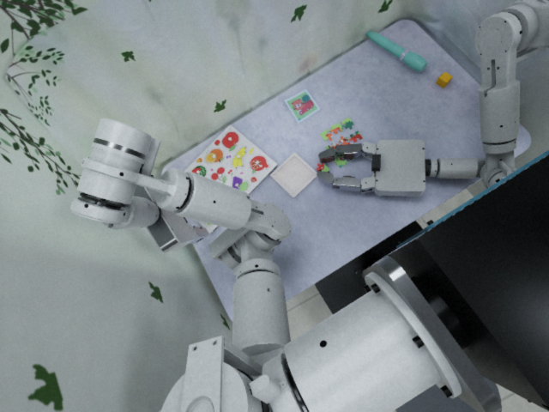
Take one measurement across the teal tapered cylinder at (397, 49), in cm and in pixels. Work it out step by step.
True size ≈ 22.9 cm
Opposite edges: (368, 30), (424, 68)
Apparent size = sqrt((424 - 368)^2 + (68 - 30)^2) = 68 px
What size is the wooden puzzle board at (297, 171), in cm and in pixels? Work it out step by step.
True size ≈ 10.6 cm
Opposite edges: (282, 187), (306, 163)
Apparent size = sqrt((306 - 282)^2 + (187 - 163)^2) = 34 px
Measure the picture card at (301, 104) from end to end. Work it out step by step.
True size ≈ 8.6 cm
Opposite edges: (290, 112), (312, 98)
Apparent size = sqrt((312 - 290)^2 + (112 - 98)^2) = 26 px
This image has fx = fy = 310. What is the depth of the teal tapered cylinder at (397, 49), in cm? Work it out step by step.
Depth = focal length * true size / apparent size = 310 * 22.9 / 68 = 104.4 cm
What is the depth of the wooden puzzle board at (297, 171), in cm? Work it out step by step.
Depth = focal length * true size / apparent size = 310 * 10.6 / 34 = 96.6 cm
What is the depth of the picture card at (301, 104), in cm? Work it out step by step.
Depth = focal length * true size / apparent size = 310 * 8.6 / 26 = 102.5 cm
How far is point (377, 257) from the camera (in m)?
1.310
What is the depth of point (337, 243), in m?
0.884
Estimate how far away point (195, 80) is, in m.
0.835
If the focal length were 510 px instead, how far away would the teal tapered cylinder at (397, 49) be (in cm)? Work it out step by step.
Depth = focal length * true size / apparent size = 510 * 22.9 / 68 = 171.8 cm
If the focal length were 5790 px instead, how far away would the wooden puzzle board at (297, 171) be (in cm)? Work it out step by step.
Depth = focal length * true size / apparent size = 5790 * 10.6 / 34 = 1805.1 cm
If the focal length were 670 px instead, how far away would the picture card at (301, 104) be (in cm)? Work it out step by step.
Depth = focal length * true size / apparent size = 670 * 8.6 / 26 = 221.6 cm
